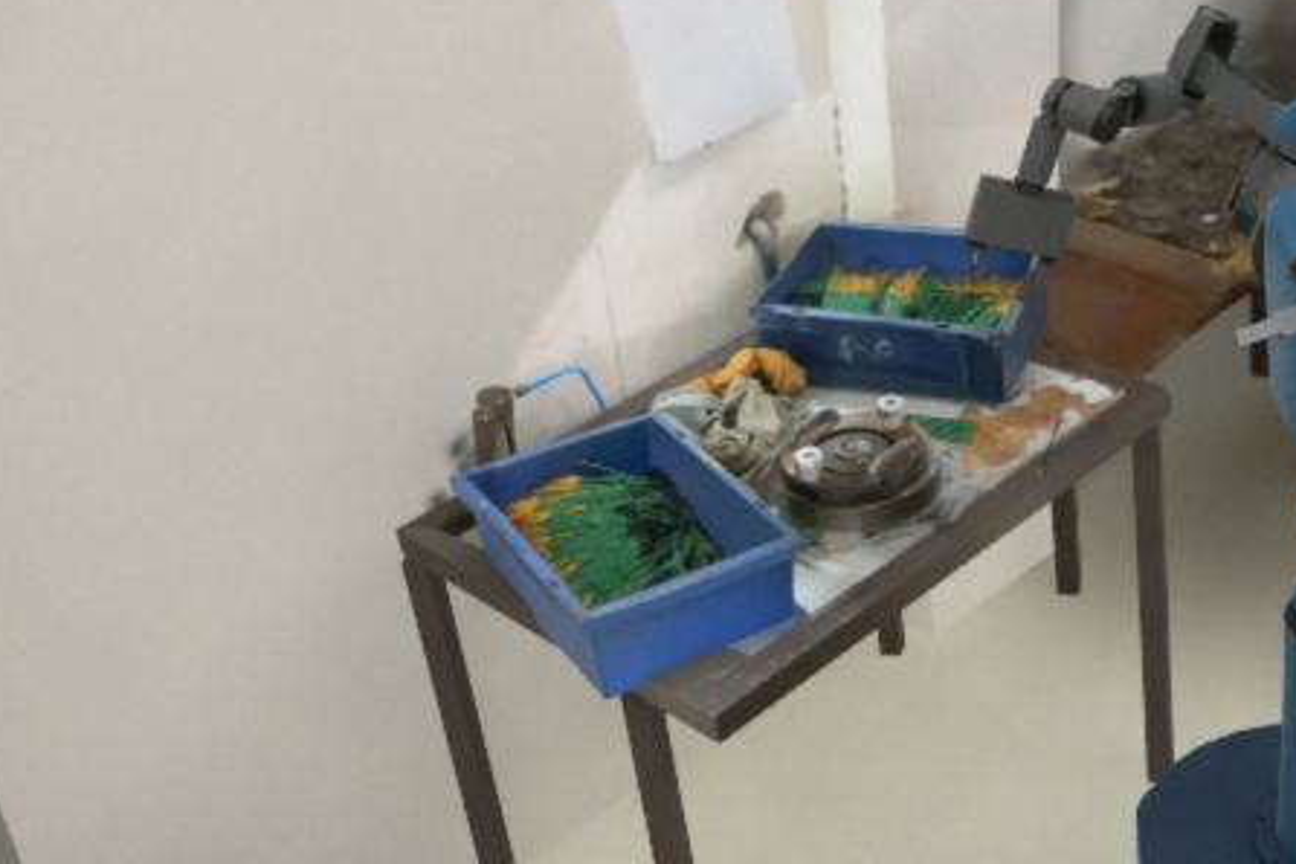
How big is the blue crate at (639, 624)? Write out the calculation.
Real span ≈ 33.6 cm
Edge pixels: (519, 593), (750, 490)
Apparent span = √((750 − 519)² + (593 − 490)²) = 253 px
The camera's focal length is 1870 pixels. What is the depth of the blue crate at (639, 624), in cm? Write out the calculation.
Depth = focal length × real span ÷ apparent span = 1870 × 33.6 ÷ 253 = 248.3 cm
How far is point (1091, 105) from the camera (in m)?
2.456
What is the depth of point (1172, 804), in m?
2.688
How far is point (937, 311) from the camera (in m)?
2.937
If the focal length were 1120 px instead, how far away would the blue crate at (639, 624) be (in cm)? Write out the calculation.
Depth = focal length × real span ÷ apparent span = 1120 × 33.6 ÷ 253 = 148.7 cm
